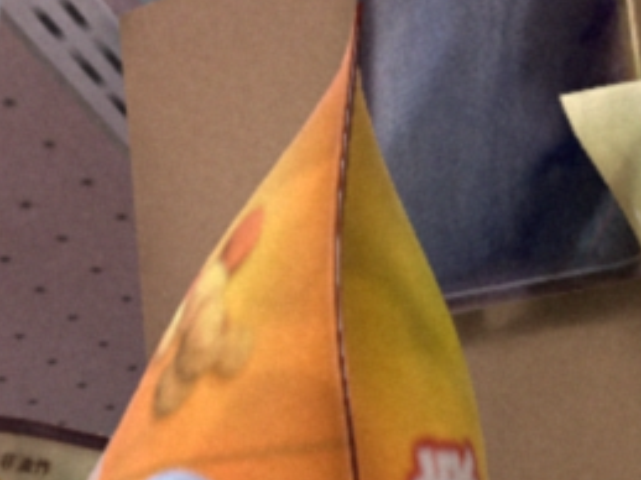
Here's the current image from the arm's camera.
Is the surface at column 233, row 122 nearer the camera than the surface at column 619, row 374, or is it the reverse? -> The surface at column 619, row 374.
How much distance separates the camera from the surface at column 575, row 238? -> 33.6 cm.
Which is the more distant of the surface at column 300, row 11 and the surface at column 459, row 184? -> The surface at column 300, row 11.
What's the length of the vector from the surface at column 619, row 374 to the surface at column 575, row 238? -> 3.5 cm.
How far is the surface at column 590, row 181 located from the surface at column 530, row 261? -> 2.6 cm.
